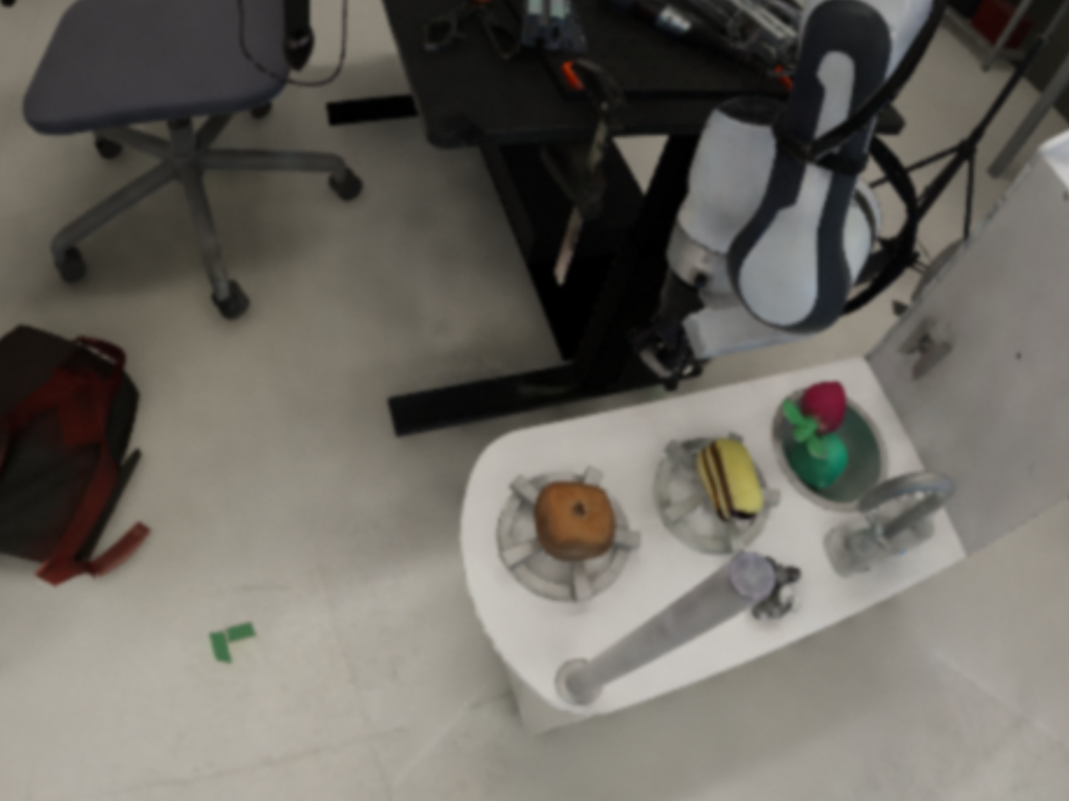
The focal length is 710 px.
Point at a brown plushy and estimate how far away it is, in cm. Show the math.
Position in the image: (578, 527)
Edge pixels: (533, 521), (614, 521)
Apparent size = 614 − 533 = 81 px
Physical size ≈ 7.1 cm
Distance = focal length × physical size / apparent size = 710 × 7.1 / 81 = 62.2 cm
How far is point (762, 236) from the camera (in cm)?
49.2
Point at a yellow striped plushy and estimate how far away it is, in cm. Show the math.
Position in the image: (723, 471)
Edge pixels: (712, 442), (750, 519)
Apparent size = √((750 − 712)² + (519 − 442)²) = 86 px
Physical size ≈ 8.5 cm
Distance = focal length × physical size / apparent size = 710 × 8.5 / 86 = 70.2 cm
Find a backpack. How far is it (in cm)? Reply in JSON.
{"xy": [50, 459], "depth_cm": 98.9}
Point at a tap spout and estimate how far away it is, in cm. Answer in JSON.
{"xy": [911, 480], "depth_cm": 59.3}
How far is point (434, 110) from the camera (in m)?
0.615
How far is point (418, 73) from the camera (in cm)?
64.4
